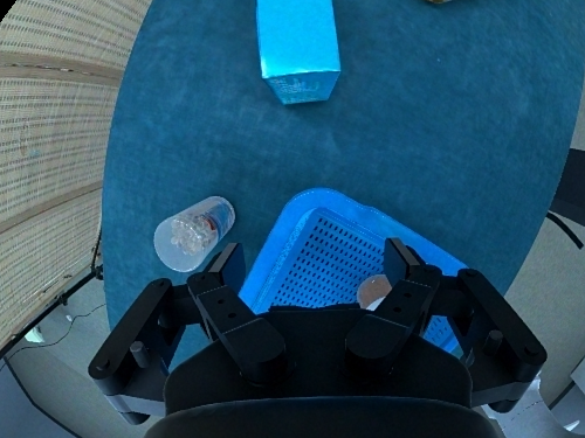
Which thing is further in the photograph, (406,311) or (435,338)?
(435,338)

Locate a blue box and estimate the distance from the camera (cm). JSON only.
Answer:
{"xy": [300, 56], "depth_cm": 16.0}

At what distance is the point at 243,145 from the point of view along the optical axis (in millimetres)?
314

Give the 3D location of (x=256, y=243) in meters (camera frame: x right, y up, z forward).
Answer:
(-0.048, -0.033, 0.351)

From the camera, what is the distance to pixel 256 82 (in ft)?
0.952

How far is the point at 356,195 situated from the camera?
1.061 ft

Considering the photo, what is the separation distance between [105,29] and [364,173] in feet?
2.917

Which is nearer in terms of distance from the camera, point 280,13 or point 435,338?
point 280,13

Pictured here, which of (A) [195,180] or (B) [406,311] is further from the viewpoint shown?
(A) [195,180]

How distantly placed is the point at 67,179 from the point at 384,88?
109.3cm

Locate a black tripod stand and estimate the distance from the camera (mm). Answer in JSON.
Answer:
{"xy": [97, 271], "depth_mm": 801}

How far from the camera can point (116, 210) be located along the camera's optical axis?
13.82 inches

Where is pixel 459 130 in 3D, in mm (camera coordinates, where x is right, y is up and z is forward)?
(215, 122, 286)

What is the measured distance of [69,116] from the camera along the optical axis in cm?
62.7

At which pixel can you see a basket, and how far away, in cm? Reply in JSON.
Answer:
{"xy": [275, 252], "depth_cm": 23.8}

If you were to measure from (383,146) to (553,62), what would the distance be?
0.370 meters

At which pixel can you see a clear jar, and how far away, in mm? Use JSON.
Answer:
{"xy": [221, 219], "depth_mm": 291}

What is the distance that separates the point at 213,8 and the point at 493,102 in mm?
396

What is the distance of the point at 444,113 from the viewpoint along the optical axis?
28.2cm

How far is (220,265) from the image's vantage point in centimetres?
11.8

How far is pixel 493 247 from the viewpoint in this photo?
32.9cm
